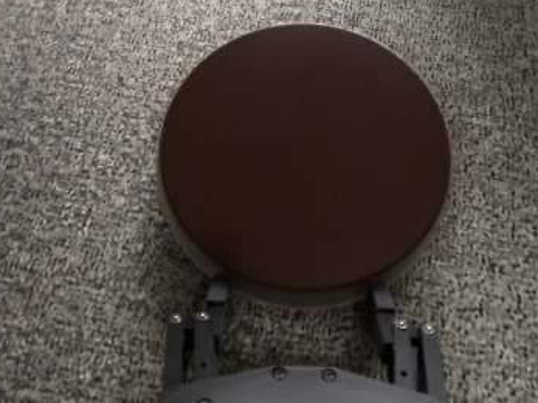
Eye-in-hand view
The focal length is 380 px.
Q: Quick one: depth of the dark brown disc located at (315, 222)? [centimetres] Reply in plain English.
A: From the viewpoint of this photo, the dark brown disc located at (315, 222) is 17.3 centimetres away.
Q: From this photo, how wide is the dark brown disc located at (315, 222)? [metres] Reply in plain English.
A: The span of the dark brown disc located at (315, 222) from edge to edge is 0.140 metres.
